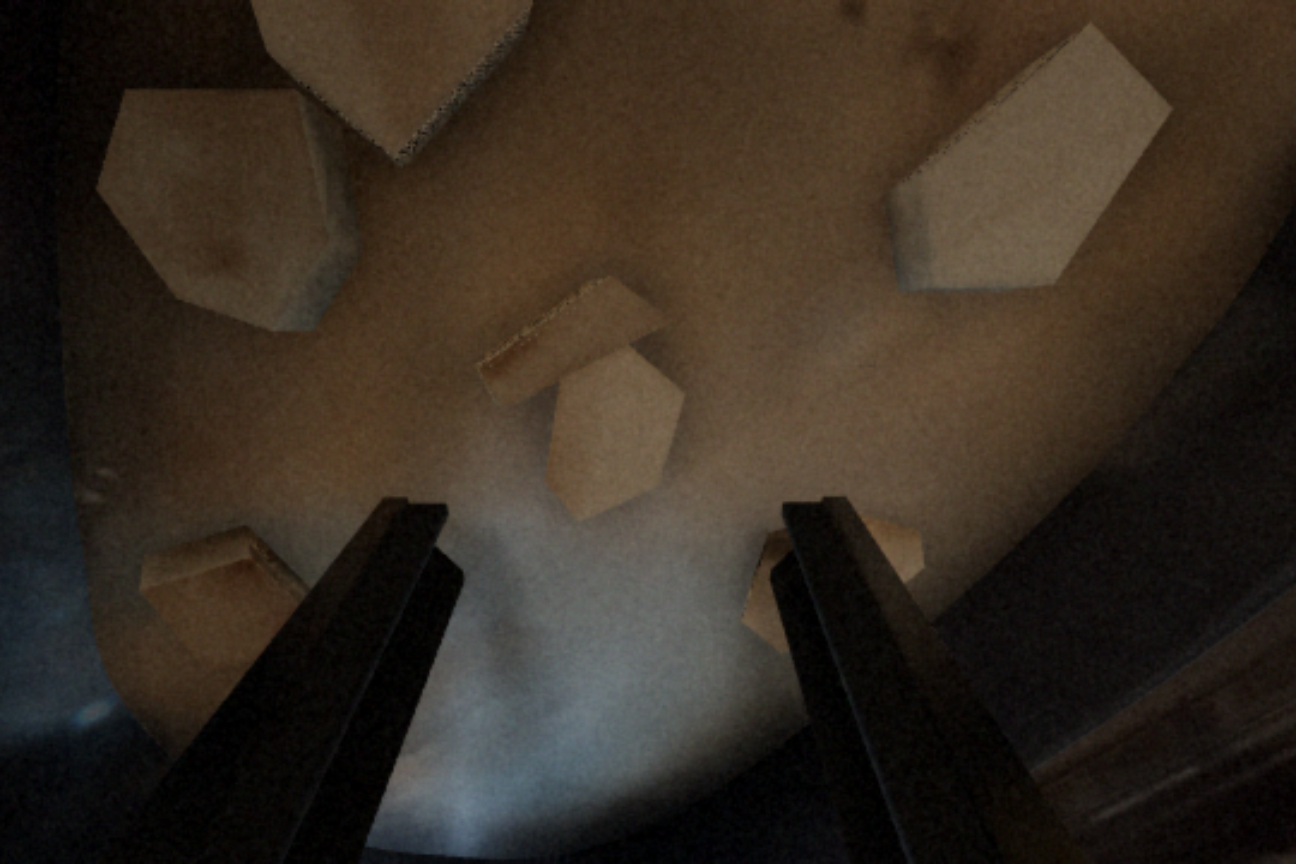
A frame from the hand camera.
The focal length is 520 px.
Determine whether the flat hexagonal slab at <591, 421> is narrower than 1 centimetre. No
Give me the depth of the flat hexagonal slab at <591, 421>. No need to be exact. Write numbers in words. Ten centimetres
